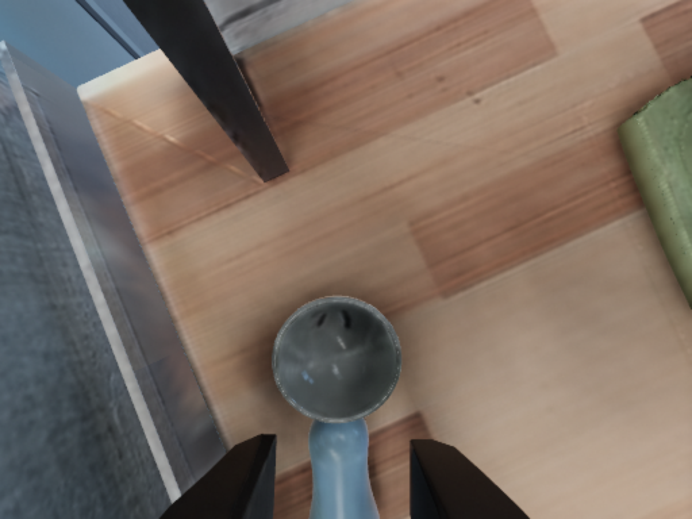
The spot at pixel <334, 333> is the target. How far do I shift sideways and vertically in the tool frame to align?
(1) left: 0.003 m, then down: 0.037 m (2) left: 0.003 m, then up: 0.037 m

2

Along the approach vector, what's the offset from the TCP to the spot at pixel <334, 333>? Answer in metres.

0.016 m

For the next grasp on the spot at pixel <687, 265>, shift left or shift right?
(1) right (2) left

1

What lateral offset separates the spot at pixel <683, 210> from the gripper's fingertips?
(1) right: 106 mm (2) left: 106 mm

1

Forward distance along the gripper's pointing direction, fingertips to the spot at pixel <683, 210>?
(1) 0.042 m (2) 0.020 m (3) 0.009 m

3

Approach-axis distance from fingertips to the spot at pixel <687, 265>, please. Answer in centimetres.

1.0 cm

